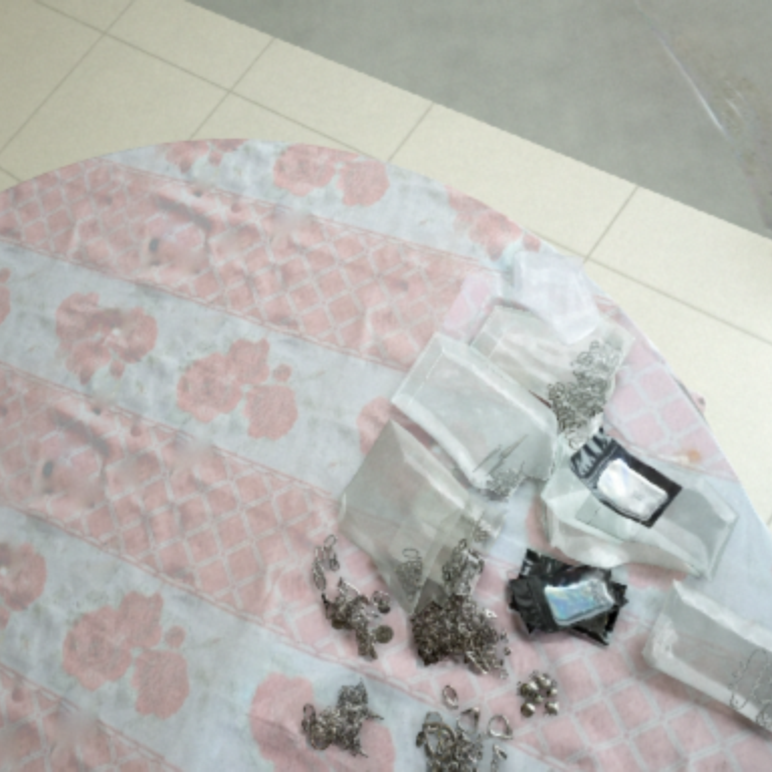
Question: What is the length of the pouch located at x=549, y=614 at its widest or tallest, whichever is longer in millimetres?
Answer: 90

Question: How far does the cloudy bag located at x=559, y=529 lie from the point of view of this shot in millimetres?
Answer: 678

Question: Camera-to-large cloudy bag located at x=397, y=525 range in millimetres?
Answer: 690

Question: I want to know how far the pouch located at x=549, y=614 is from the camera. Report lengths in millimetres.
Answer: 651

